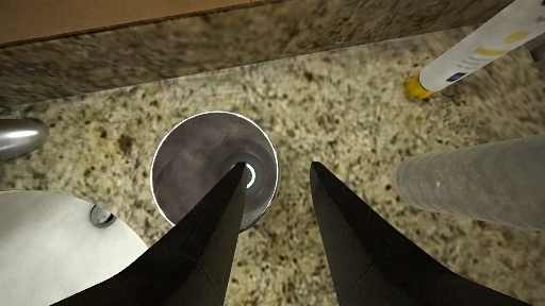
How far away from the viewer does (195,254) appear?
0.142ft

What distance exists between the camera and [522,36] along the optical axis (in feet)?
0.45

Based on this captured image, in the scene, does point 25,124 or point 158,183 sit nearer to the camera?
point 158,183

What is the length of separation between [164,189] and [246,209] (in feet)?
0.29

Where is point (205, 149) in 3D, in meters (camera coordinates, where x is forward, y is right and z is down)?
(0.174, -0.066, -0.004)

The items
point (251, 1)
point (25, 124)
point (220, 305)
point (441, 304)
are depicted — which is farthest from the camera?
point (25, 124)

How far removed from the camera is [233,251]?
0.235 feet

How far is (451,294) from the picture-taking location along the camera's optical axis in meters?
0.03

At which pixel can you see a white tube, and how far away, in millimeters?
(497, 43), 145 millimeters

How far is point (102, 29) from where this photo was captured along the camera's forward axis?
15.8 cm

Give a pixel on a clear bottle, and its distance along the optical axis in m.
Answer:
[429, 181], 0.161 m

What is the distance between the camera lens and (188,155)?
5.88 inches

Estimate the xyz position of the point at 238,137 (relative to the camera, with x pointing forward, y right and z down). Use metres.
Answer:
(0.186, -0.035, -0.016)

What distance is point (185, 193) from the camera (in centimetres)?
14.3

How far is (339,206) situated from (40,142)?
35.2 cm

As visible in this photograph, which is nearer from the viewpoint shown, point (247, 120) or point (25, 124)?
point (247, 120)

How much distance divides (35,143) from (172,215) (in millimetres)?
258

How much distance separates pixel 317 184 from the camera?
2.99 inches
